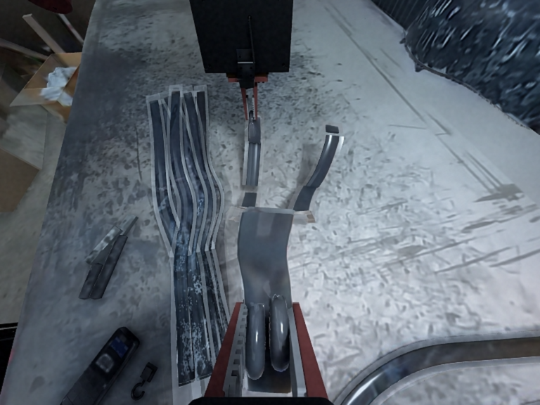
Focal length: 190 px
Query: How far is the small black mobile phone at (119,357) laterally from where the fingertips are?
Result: Left 233 mm.
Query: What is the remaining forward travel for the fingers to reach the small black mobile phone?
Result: 155 mm.
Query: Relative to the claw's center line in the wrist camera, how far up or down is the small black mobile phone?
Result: Down 208 mm.
